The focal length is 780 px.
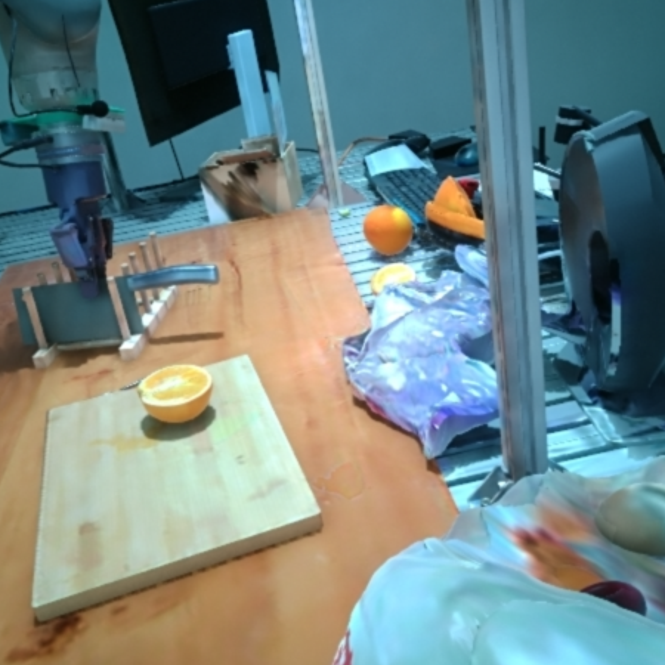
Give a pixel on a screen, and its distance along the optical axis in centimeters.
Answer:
(182, 9), 153.0 centimeters

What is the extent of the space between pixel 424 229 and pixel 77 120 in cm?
49.3

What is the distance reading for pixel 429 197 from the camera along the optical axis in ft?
4.605

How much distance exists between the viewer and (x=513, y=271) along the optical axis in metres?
0.568

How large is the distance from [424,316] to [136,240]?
0.861 meters

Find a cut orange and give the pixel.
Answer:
(169, 373)

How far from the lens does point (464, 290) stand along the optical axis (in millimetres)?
831

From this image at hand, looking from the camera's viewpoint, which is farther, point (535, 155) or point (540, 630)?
point (535, 155)

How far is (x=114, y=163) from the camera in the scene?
5.498 ft

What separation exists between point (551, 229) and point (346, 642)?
732mm

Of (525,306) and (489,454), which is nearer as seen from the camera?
(525,306)

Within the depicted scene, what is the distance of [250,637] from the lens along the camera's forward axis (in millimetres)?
579

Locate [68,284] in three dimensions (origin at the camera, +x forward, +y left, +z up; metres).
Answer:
(1.055, 0.353, 0.064)

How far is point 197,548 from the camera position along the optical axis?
65.2cm

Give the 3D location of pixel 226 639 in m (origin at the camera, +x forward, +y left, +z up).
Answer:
(0.582, 0.078, -0.226)

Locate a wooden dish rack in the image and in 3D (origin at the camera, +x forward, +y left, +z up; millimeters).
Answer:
(149,322), at (1087, 252, 13)

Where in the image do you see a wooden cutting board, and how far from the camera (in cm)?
[170, 482], 74.3 cm

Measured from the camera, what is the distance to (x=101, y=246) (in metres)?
1.046

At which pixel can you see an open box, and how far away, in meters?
(247, 182), 1.491 meters

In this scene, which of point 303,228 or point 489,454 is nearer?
point 489,454

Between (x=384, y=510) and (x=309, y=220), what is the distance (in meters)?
0.844

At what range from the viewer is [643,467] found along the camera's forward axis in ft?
1.747
